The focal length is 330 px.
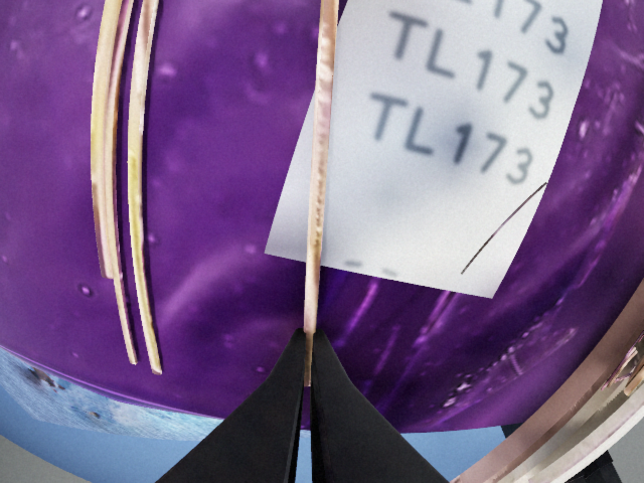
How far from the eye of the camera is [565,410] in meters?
0.129

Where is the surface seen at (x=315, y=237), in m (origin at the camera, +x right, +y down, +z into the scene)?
(-0.002, -0.001, 0.083)

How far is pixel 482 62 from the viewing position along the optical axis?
0.065 metres

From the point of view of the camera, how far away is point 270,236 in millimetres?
86

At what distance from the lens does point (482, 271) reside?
0.094 metres

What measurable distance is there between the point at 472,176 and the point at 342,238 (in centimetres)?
3.9

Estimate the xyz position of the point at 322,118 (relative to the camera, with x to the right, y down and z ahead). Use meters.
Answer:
(0.000, -0.027, 0.069)

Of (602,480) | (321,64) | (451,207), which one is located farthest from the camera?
(602,480)

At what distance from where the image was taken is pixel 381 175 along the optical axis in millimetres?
79

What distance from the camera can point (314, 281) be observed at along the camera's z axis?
0.291ft

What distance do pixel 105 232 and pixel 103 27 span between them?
0.187 feet

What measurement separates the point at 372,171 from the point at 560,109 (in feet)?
0.192

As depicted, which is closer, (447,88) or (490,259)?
(447,88)

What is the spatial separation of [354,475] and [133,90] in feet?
0.297

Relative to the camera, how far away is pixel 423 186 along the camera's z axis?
0.080 meters

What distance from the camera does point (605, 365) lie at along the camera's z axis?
4.52 inches

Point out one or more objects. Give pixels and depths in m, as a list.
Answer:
- thin bamboo stick [318, 172]: 0.075 m
- pale wooden board [599, 436]: 0.099 m

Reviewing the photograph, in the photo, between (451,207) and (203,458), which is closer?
(203,458)
